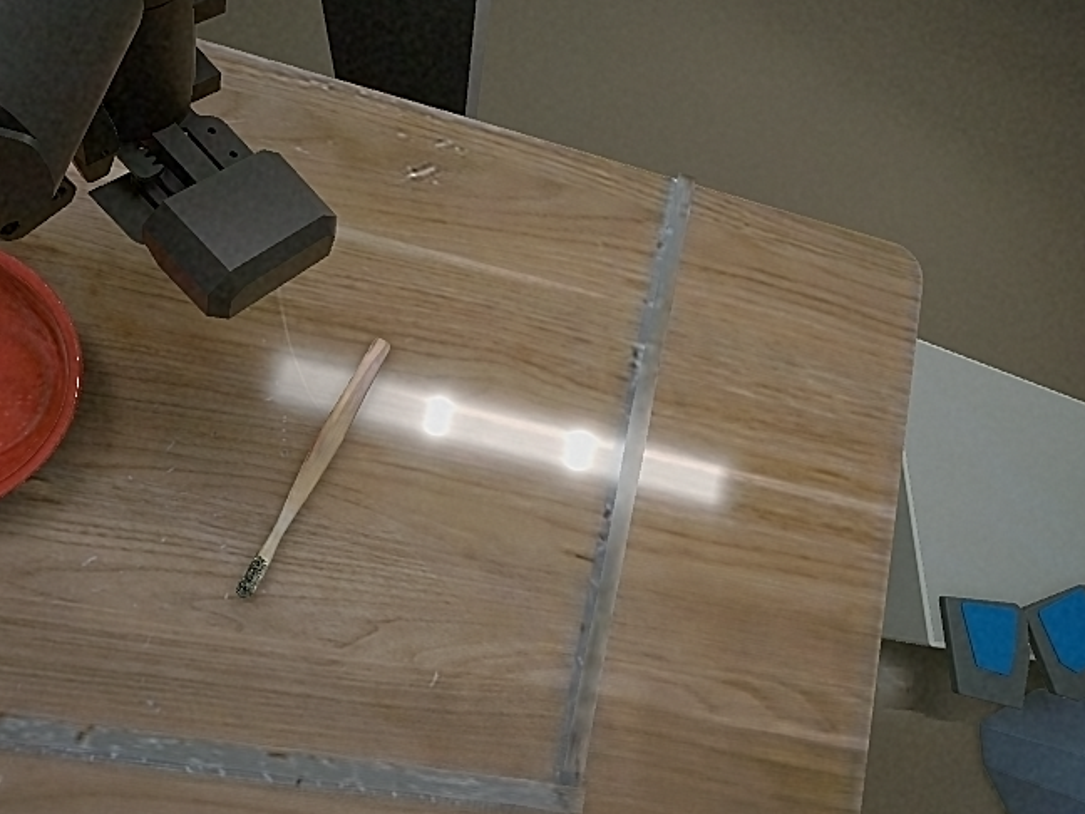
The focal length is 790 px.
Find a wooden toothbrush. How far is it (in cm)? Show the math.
Position in the image: (339, 424)
Edge pixels: (245, 597), (382, 340)
Size in pixels = √((382 − 245)² + (597 − 340)²) = 291 px
True size ≈ 18.8 cm
Depth = focal length × true size / size in pixels = 790 × 18.8 / 291 = 51.0 cm
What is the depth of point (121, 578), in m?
0.492
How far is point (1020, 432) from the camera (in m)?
1.339
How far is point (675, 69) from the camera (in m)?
1.631
